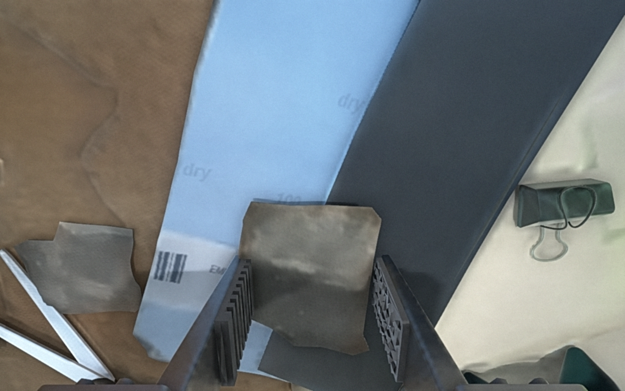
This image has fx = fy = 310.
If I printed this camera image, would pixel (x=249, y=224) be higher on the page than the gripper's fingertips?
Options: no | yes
yes
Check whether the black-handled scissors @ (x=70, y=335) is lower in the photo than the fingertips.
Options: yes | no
yes
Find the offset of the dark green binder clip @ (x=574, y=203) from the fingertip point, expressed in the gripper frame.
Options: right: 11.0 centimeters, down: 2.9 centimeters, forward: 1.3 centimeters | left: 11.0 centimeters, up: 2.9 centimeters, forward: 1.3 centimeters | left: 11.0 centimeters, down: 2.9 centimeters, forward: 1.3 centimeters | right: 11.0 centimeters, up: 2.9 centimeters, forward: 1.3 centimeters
right: 11.0 centimeters, up: 2.9 centimeters, forward: 1.3 centimeters
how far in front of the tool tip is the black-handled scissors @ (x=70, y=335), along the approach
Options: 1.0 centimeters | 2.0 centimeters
2.0 centimeters
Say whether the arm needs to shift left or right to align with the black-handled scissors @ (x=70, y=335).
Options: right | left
left
